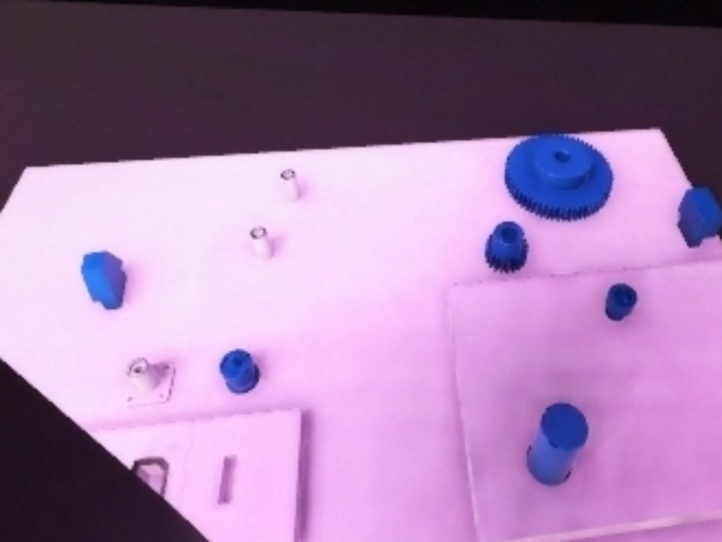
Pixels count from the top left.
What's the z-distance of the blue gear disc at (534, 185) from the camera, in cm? 30.4 cm.
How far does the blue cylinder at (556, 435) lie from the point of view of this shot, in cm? 19.3 cm.
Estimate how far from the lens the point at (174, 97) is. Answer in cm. 40.1 cm.
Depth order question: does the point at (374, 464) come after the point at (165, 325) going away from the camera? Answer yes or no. No.
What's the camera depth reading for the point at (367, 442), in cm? 25.1 cm.
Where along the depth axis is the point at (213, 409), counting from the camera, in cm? 26.8 cm.
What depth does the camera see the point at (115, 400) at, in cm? 27.6 cm.
